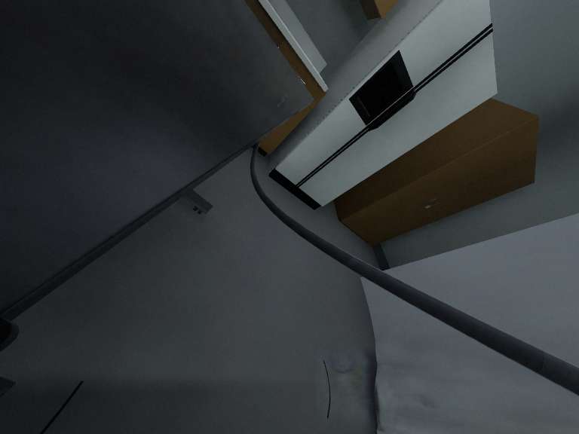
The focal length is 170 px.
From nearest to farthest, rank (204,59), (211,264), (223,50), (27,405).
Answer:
1. (204,59)
2. (223,50)
3. (27,405)
4. (211,264)

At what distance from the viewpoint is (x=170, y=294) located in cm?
71.8

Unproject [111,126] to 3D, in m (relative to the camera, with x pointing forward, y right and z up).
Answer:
(0.076, -0.081, 0.041)

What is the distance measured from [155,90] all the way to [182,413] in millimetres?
951

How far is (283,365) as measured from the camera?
91.6 centimetres

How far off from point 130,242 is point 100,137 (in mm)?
881

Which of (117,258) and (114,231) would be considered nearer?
(114,231)

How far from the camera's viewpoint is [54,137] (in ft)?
0.200

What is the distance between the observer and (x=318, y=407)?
94.3 centimetres

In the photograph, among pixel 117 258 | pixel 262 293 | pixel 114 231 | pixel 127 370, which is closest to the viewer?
pixel 114 231

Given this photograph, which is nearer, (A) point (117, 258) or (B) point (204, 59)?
(B) point (204, 59)

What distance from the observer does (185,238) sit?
2.867ft

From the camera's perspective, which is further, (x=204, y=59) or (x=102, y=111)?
(x=204, y=59)

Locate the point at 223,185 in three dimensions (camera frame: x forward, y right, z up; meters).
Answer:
(1.237, -0.486, 0.230)

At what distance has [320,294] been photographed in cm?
142.4

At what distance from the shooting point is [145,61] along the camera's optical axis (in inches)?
4.31

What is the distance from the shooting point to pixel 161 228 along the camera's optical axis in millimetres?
817

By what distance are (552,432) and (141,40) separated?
1859 millimetres

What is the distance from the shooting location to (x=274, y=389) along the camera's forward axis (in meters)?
0.828

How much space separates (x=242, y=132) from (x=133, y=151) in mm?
94

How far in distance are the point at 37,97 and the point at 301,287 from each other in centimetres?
138.4

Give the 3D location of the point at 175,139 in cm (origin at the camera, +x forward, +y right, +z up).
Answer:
(9.8, -6.7, 4.6)

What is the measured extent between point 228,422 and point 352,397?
92.9cm
